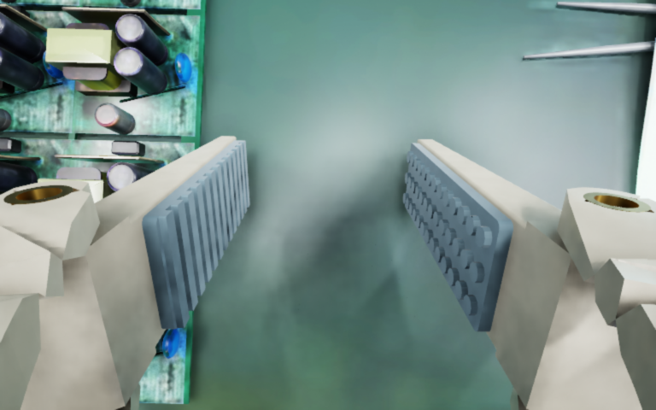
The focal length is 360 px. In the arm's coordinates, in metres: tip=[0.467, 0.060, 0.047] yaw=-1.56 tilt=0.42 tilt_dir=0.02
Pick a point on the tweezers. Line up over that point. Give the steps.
Tweezers: at (590, 50)
Spot straight below the gripper: (326, 175)
Error right in the image ≈ 0.080 m
Error up in the image ≈ 0.039 m
Image right, in the arm's axes = (cos(yaw), sin(yaw)) = (cos(-1.56), sin(-1.56)) = (0.011, -1.000)
Image up, in the arm's axes = (-sin(yaw), cos(yaw)) = (1.000, 0.011)
Move = error right × image right + error up × image up = 0.080 × (0.011, -1.000) + 0.039 × (1.000, 0.011) = (0.040, -0.080) m
New position = tip + move = (0.467, 0.060) + (0.040, -0.080) = (0.507, -0.020) m
Length of the move = √(0.040² + (-0.080)²) = 0.089 m
Lined up already (within 0.02 m)? 0.089 ≥ 0.02, so no
